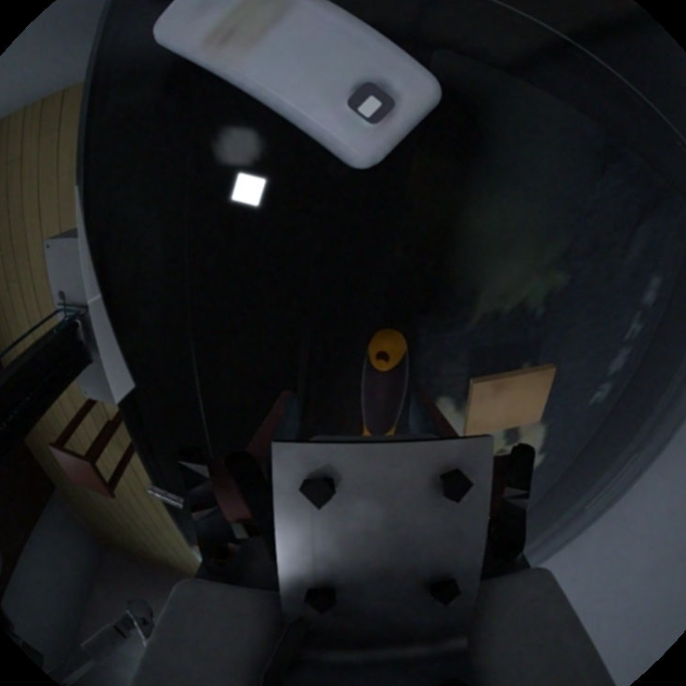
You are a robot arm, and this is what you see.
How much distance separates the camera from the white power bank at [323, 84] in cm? 10.3
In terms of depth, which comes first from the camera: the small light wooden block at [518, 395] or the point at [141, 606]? small light wooden block at [518, 395]
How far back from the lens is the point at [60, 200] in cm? 80.7
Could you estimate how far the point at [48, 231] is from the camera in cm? 86.6
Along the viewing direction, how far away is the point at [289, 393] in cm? 15.4
